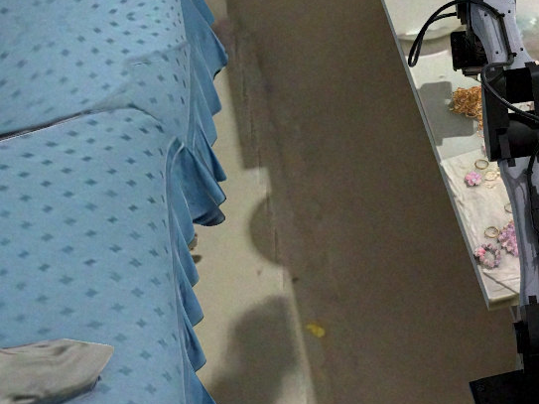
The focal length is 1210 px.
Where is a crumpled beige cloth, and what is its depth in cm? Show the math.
Position in the image: (40, 388)
Edge pixels: (49, 339), (60, 403)
Apparent size = √((60 − 49)² + (403 − 339)²) = 65 px
Physical size ≈ 9.8 cm
Distance from the camera = focal length × physical size ÷ apparent size = 1210 × 9.8 ÷ 65 = 182.4 cm
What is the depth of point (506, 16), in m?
1.692
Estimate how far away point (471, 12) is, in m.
1.733
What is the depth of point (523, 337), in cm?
157.1
